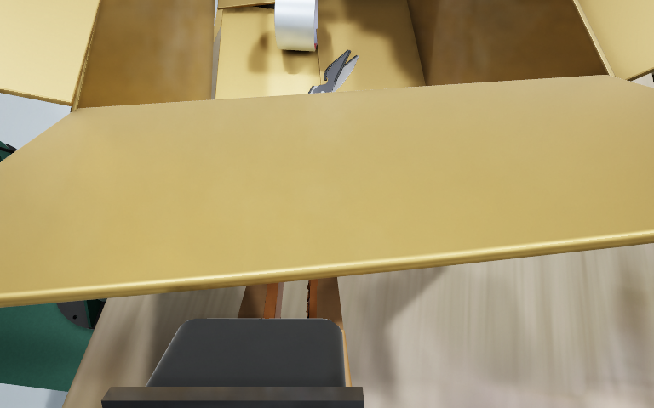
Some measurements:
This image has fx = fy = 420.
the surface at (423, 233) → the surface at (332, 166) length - 4.7 centimeters
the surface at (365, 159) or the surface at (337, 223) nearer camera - the surface at (337, 223)
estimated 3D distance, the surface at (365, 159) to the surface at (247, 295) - 6.1 centimeters
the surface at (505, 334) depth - 42.1 centimeters
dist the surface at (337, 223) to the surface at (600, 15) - 23.4 centimeters
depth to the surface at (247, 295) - 11.5 centimeters
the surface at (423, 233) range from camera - 10.4 centimeters
